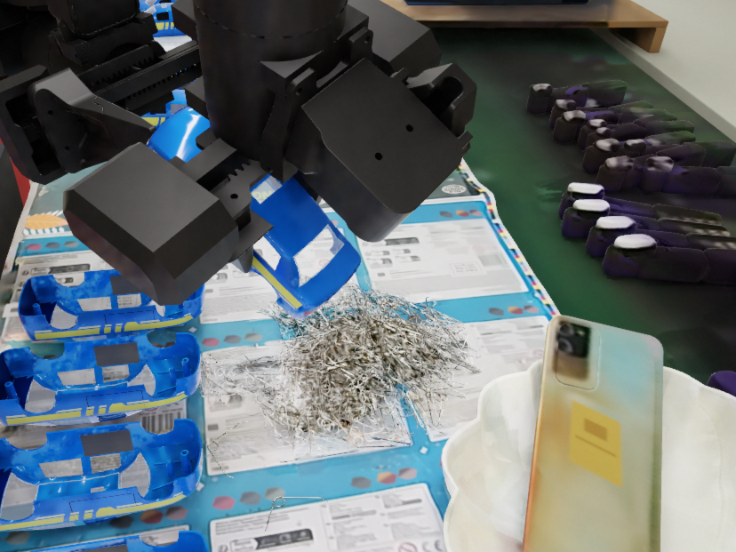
Query: Depth of the smartphone at (604, 445) from the viewer?
Result: ~42.1cm.
Query: how far is it the smartphone at (604, 445) to point (559, 357)
Result: ~5.8cm.
Query: Tell which is farther away: point (687, 100) or point (559, 357).
Result: Point (687, 100).
Query: Can you tell how far point (150, 403) is from the camera?
Result: ~46.1cm.
Query: Camera-to-point (491, 423) range?
Result: ~44.9cm.
Query: Compute the norm of the vector from point (402, 284) to point (491, 423).
Result: ~18.6cm.
Query: What's the range from the camera to point (402, 284)?
Result: ~60.7cm.
